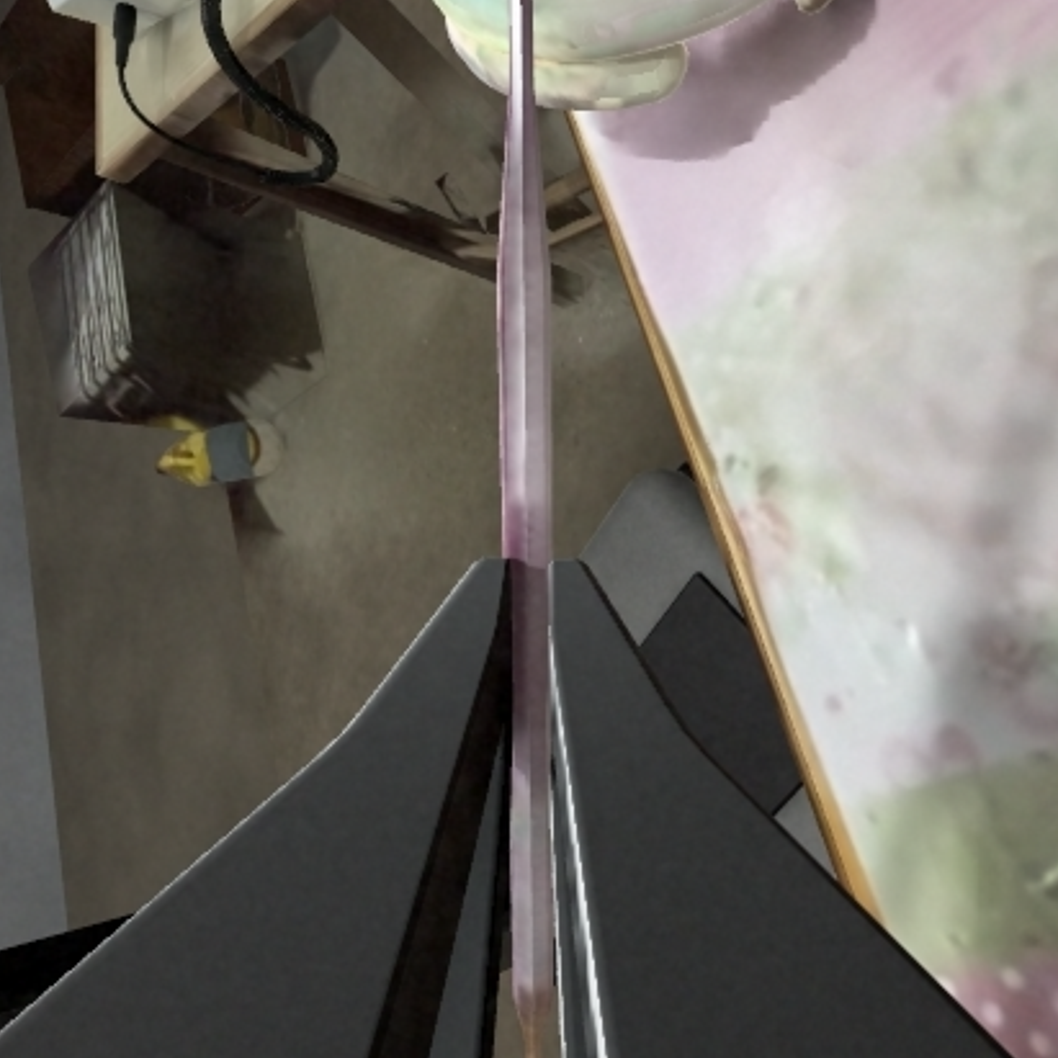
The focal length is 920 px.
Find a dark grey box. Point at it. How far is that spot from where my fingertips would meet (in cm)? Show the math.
Where the fingertips would meet: at (531, 608), depth ≈ 8.9 cm
Dark grey box: at (106, 294), depth ≈ 147.3 cm
Ahead = object depth - fingertip depth = 147.3 - 8.9 = 138.4 cm
Right of the fingertips ≈ -71.0 cm
Down from the fingertips ≈ -34.5 cm
Total distance = √(ahead² + right² + down²) = √(138.4² + (-71.0)² + (-34.5)²) = 159.3 cm
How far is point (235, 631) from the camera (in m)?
1.842
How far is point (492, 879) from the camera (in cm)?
7.3
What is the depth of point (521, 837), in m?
0.096
